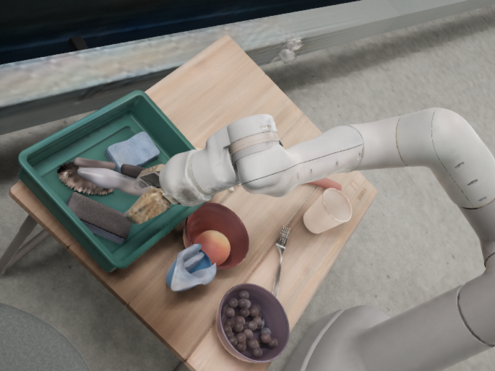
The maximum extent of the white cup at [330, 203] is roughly 0.12 metres.
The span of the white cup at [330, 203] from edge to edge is 0.08 metres.
